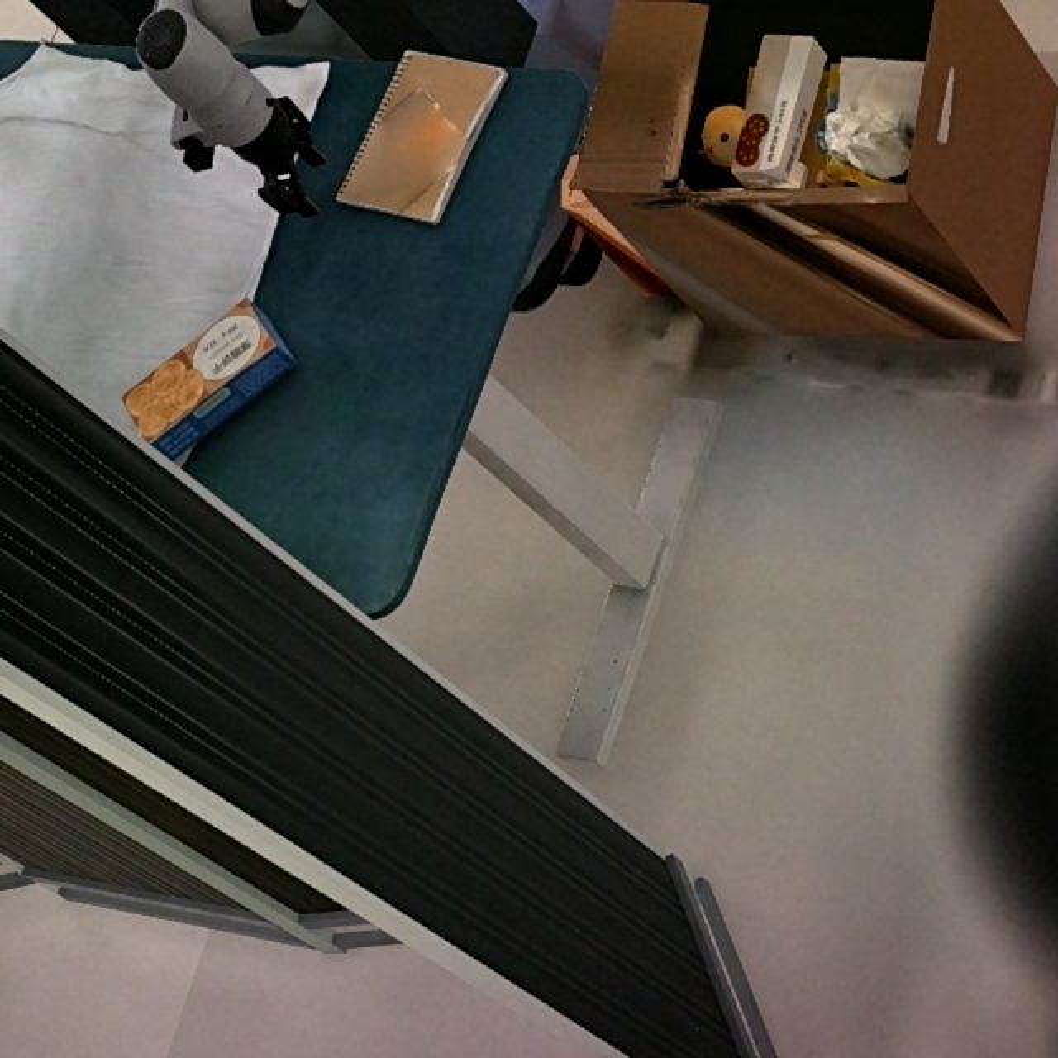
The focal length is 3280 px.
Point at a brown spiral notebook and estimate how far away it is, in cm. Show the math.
Pixel: (453, 113)
Endpoints: (384, 213), (456, 59)
Size in pixels = sqrt((456 - 384)^2 + (213 - 59)^2) = 170 px
Actual size: about 21.6 cm
Distance = focal length * actual size / size in pixels = 3280 * 21.6 / 170 = 416.8 cm
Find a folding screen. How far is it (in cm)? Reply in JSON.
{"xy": [207, 706], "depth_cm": 302.3}
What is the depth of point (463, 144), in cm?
392.8
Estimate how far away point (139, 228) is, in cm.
414.4
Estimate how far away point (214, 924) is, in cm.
453.0
